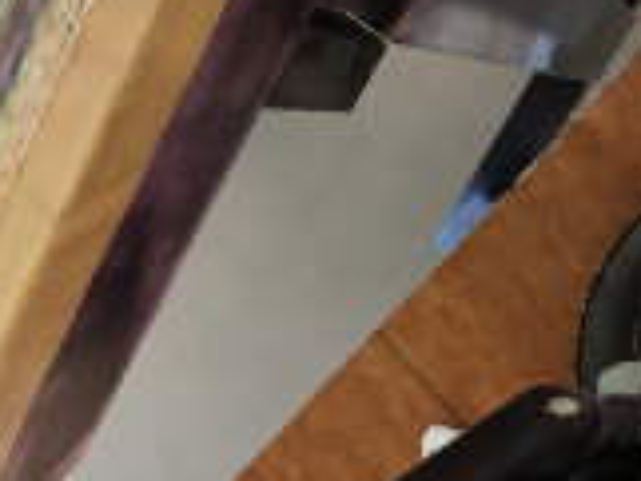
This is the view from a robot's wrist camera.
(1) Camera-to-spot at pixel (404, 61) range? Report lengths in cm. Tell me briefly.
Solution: Around 105.9 centimeters.
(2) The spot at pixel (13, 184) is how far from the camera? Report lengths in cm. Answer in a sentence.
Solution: It's 27.0 centimeters away.
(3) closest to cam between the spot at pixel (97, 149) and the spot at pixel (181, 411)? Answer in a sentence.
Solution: It looks like the spot at pixel (97, 149) is nearer.
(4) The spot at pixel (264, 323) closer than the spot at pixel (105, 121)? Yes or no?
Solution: No
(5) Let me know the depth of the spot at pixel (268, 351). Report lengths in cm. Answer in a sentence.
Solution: It's about 122.7 centimeters away.
